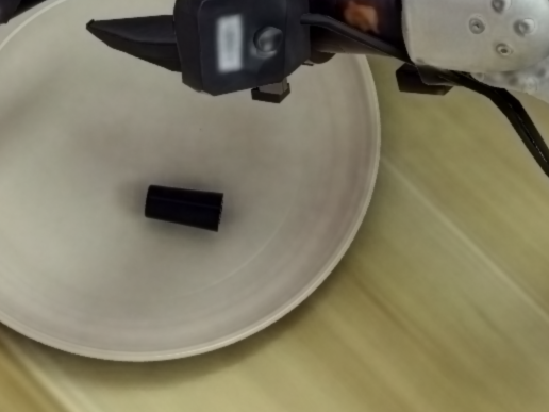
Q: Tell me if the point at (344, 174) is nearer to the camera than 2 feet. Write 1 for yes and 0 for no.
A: 0
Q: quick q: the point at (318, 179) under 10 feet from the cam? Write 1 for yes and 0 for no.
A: 1
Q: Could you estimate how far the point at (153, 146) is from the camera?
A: About 4.4 feet.
